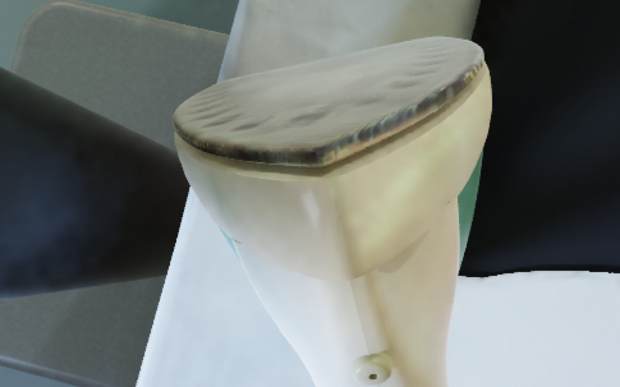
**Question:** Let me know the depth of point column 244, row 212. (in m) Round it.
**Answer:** 0.14 metres.

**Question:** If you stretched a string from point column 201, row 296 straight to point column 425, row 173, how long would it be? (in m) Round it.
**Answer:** 0.25 metres.

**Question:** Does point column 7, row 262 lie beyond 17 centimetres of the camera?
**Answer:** Yes.

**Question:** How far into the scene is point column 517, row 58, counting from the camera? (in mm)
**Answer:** 355 millimetres.

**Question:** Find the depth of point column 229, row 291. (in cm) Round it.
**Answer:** 36 centimetres.

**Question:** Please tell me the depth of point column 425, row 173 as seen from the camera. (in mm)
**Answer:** 137 millimetres.

